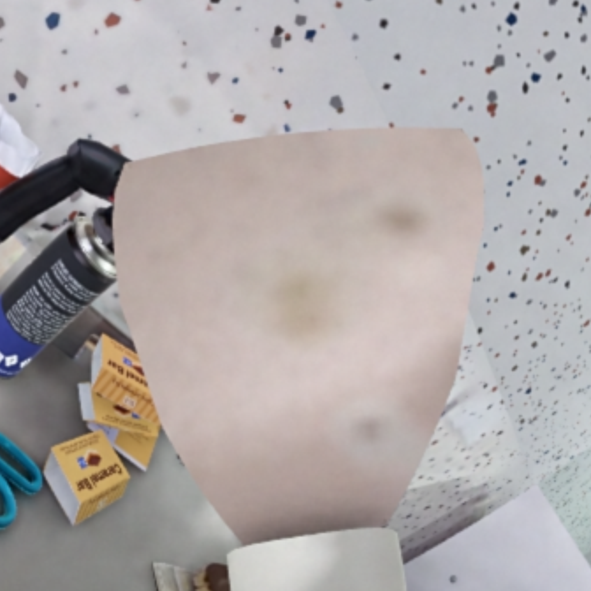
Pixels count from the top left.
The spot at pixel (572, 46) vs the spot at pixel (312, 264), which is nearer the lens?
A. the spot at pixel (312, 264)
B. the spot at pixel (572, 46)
A.
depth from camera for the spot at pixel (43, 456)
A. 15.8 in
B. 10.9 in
A.
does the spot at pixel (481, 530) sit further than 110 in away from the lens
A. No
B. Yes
A.
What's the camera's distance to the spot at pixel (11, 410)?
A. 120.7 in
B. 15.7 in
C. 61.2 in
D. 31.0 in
B.
